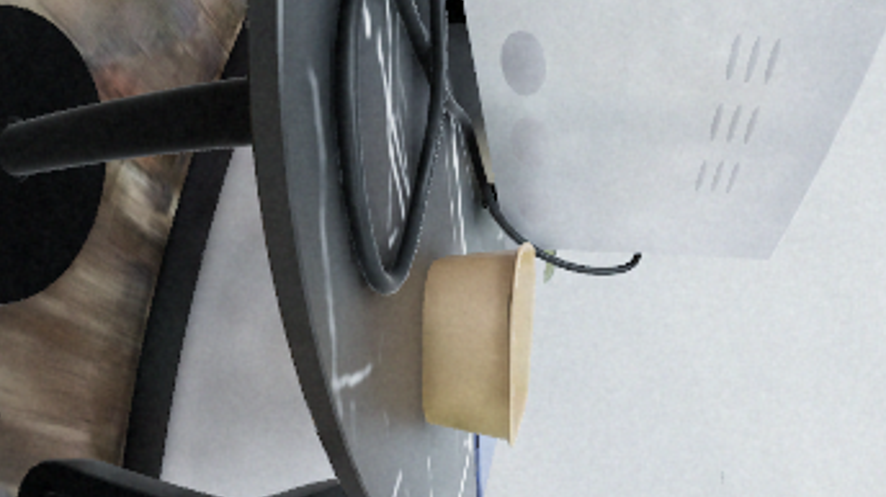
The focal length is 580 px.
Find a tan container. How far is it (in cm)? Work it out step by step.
Position in the image: (490, 369)
Endpoints: (479, 252), (479, 435)
Span in pixels = 435 - 252 = 183 px
True span ≈ 10.0 cm
Distance = focal length × true span / span in pixels = 580 × 10.0 / 183 = 31.7 cm
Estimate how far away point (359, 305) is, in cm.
21.1
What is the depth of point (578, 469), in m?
0.848
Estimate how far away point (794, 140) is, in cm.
33.6
